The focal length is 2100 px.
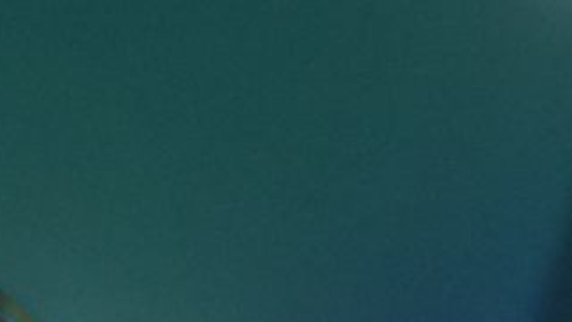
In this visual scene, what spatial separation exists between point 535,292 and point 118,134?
52.2cm

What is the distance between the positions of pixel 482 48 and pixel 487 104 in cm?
7.2

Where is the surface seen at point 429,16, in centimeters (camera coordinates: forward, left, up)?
(237.4, -16.2, 16.3)

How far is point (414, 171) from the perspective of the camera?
2.278 metres

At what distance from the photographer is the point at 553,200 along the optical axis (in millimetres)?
2225

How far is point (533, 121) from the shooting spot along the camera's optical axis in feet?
7.472

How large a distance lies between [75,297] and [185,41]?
34.0 centimetres

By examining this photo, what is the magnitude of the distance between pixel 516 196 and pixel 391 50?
24.0 cm

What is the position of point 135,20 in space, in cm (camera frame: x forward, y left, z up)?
(246.0, 17.7, 16.5)

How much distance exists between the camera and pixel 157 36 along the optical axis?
2.442 m

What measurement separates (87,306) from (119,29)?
14.21 inches

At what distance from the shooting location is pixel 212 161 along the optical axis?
7.677ft

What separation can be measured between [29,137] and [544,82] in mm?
591

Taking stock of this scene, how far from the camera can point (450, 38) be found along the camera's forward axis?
2.354m

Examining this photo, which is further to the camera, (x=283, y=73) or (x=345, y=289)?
(x=283, y=73)

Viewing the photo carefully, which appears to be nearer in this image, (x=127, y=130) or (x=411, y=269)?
(x=411, y=269)

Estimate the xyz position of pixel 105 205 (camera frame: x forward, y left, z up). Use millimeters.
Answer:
(2341, 202, -50)

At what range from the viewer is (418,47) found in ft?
7.733

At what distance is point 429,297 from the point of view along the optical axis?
219.9 centimetres

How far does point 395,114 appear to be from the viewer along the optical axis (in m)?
2.319
